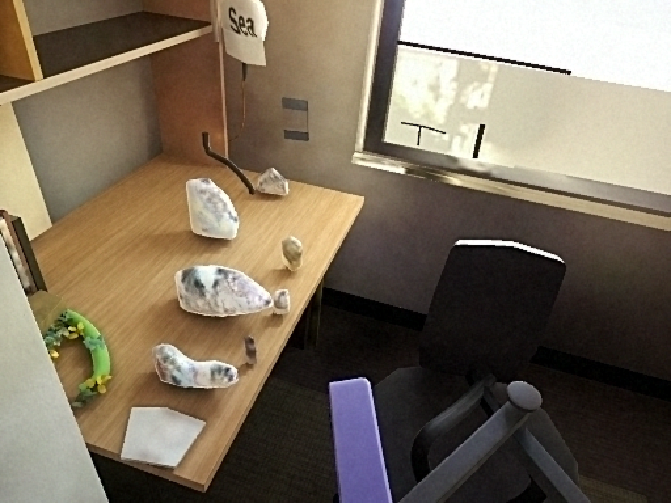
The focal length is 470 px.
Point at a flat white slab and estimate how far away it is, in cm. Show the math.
Pixel: (171, 432)
Edges: (127, 429), (192, 444)
Size in the image = sqrt((192 - 127)^2 + (444 - 429)^2) = 67 px
Actual size: about 12.5 cm
Depth = focal length * actual size / size in the image = 470 * 12.5 / 67 = 87.7 cm
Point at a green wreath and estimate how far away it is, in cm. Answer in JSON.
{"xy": [100, 376], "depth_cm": 92.8}
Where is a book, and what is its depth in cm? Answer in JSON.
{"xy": [7, 218], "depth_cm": 93.7}
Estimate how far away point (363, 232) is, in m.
2.025
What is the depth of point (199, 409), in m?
0.923
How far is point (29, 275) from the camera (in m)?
1.025
